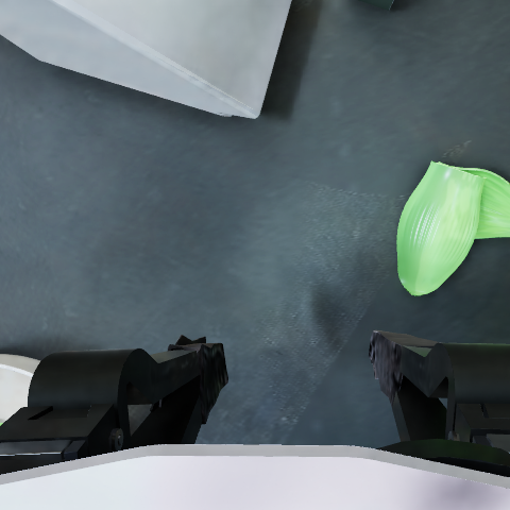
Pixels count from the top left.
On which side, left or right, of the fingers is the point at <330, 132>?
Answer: right
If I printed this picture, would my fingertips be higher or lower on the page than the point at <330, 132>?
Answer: lower
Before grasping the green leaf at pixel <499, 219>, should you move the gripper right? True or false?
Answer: true
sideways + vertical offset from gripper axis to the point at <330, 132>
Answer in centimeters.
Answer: 1 cm to the right / 9 cm up
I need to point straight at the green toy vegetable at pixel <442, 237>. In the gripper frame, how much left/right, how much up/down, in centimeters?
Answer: 7 cm to the right / 4 cm up
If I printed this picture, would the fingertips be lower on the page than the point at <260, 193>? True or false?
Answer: true
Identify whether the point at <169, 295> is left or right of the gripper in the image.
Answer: left
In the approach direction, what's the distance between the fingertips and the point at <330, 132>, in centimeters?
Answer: 7 cm
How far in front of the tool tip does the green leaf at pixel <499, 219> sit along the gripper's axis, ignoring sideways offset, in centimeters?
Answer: 7 cm
